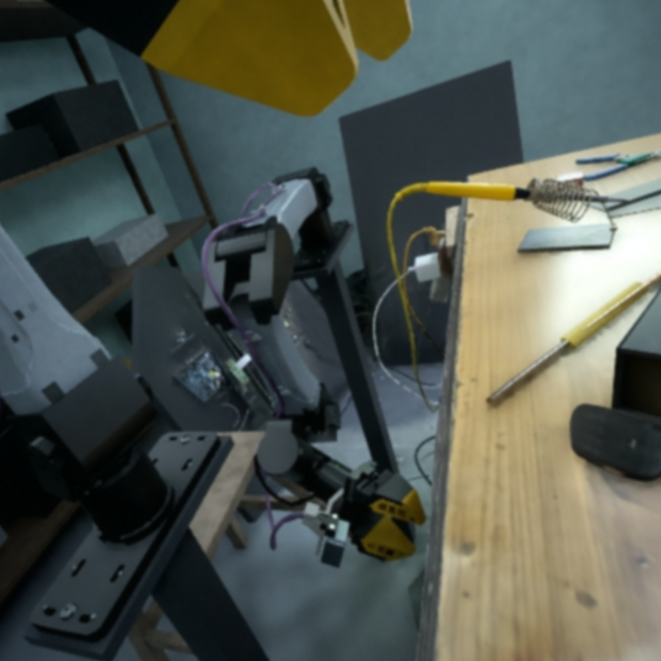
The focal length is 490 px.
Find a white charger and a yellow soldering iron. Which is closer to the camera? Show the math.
White charger: pixel (423, 268), depth: about 100.0 cm
Yellow soldering iron: pixel (462, 188), depth: about 63.4 cm
Comparison: 63.4 < 100.0
Closer: yellow soldering iron
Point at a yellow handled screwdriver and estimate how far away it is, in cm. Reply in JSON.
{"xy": [618, 305], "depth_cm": 49.0}
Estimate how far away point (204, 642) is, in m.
0.477
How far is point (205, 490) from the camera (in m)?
0.443
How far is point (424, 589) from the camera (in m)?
0.333
